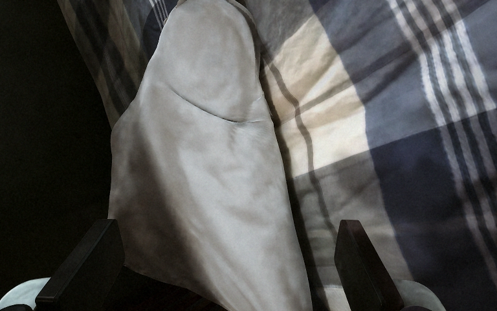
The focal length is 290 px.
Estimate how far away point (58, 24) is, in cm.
115.7
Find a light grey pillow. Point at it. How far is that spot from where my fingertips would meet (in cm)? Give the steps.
Where the fingertips would meet: at (229, 217), depth ≈ 12.5 cm
Light grey pillow: at (215, 170), depth ≈ 35.0 cm
Forward = object depth − fingertip depth = 35.0 − 12.5 = 22.5 cm
Right of the fingertips ≈ -3.2 cm
Down from the fingertips ≈ -0.9 cm
Straight-line distance = √(forward² + right² + down²) = √(22.5² + (-3.2)² + (-0.9)²) = 22.7 cm
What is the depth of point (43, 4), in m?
1.146
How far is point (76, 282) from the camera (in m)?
0.084
